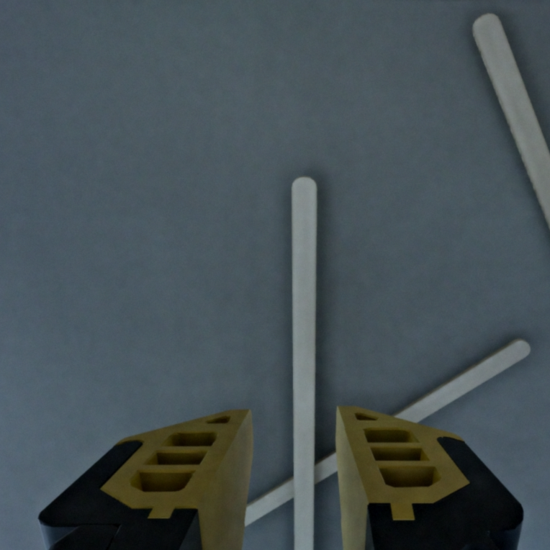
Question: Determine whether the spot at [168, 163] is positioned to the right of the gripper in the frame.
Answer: No

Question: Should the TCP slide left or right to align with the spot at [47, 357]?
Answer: Left

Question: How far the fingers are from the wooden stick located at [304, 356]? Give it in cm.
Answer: Approximately 2.1 cm

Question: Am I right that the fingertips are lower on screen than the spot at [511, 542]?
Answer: No

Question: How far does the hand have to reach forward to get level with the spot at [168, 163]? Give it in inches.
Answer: Approximately 0.7 in

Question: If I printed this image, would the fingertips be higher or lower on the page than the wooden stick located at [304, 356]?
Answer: Lower

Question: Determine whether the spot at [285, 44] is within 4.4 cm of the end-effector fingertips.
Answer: No

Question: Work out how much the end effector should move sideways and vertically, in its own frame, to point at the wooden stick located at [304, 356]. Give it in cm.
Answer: Right 0.2 cm, up 1.4 cm

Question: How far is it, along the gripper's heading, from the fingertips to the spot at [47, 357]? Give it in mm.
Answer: Approximately 18 mm

